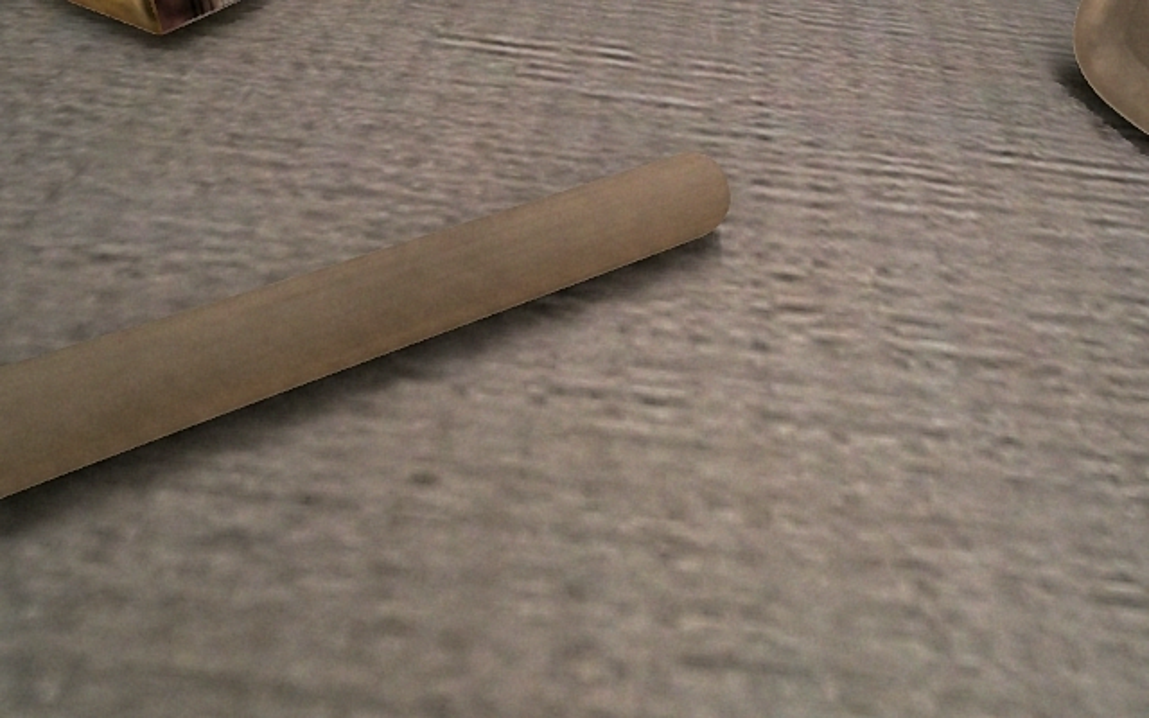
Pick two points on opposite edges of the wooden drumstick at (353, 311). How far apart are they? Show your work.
Actual size ≈ 1.4 cm
Opposite edges: (335, 264), (371, 358)
Size in the image = √((371 − 335)² + (358 − 264)²) = 101 px
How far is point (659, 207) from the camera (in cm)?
12.7
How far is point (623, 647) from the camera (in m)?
0.092
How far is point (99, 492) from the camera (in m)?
0.099
